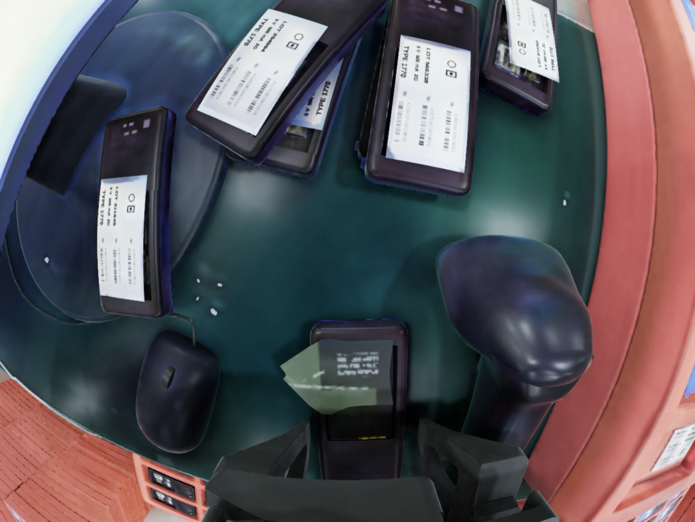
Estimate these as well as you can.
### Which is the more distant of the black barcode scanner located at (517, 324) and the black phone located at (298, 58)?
black phone

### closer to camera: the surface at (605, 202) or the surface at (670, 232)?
surface at (670, 232)

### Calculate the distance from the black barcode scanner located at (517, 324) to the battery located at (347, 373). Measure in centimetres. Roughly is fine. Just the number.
8

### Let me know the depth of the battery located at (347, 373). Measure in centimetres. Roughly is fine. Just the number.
14

